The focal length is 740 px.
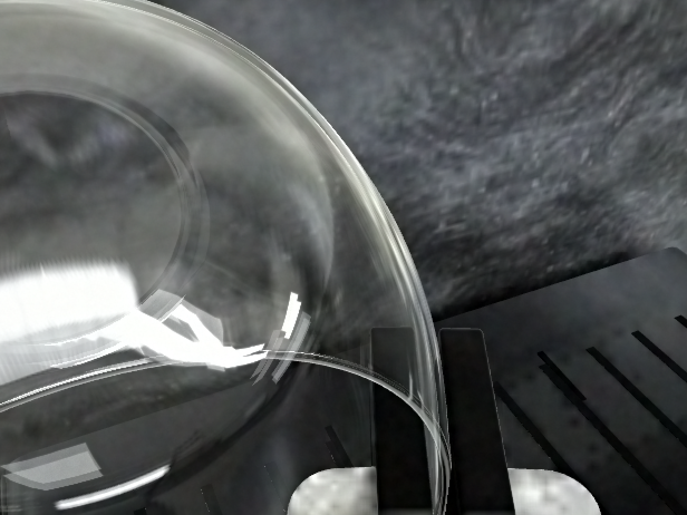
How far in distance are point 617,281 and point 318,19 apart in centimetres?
14.6

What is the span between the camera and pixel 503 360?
0.769 ft

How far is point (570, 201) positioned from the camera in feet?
0.864

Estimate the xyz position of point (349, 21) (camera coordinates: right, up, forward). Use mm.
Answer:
(2, 60, 192)

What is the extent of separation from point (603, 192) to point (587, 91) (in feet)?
0.147

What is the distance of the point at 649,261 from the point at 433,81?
4.69 inches

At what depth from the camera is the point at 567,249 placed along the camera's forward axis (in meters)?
0.277

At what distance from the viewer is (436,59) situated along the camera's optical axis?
0.209 m

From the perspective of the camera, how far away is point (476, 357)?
114 mm

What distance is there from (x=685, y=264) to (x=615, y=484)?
0.110 metres

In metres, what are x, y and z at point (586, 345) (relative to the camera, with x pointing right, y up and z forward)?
(0.079, -0.028, 0.239)

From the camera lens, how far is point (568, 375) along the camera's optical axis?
22.8 cm

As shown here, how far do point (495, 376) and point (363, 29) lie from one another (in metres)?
0.110

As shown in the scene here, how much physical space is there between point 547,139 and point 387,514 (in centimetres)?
17.6

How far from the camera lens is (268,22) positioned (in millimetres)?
184

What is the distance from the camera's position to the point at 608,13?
8.81 inches

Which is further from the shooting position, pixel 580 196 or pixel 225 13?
pixel 580 196

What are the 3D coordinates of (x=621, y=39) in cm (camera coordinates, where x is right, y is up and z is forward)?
(8.6, 6.7, 23.1)

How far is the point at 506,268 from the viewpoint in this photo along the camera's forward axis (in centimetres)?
27.0
